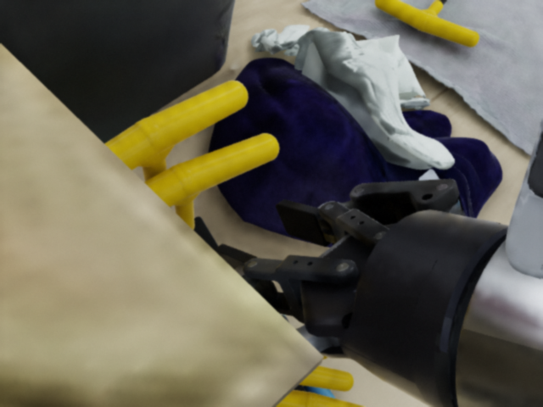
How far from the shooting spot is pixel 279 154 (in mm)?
502

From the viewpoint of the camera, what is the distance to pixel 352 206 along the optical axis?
1.096 ft

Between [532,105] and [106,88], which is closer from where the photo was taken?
[106,88]

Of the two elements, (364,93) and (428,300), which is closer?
(428,300)

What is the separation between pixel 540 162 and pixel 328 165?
0.299m

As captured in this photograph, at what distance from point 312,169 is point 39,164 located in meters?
0.339

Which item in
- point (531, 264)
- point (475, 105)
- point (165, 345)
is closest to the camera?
point (165, 345)

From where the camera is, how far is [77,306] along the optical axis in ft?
0.472

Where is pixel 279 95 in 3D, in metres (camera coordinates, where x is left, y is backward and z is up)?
(-0.007, -0.510, 0.090)

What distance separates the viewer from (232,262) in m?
0.333

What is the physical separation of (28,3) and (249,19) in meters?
0.304

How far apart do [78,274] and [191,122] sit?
0.658 feet

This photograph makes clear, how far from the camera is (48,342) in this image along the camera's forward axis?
0.139m

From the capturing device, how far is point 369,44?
61.8 centimetres

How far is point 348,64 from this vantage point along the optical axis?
49.9 cm

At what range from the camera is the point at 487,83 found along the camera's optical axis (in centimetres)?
66.1

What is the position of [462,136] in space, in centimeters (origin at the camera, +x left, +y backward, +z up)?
(-19.4, -62.1, 6.8)
